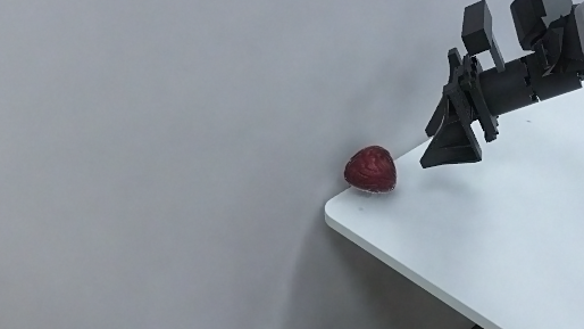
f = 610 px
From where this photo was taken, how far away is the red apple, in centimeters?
81.3 cm.
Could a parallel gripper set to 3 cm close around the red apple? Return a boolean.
False
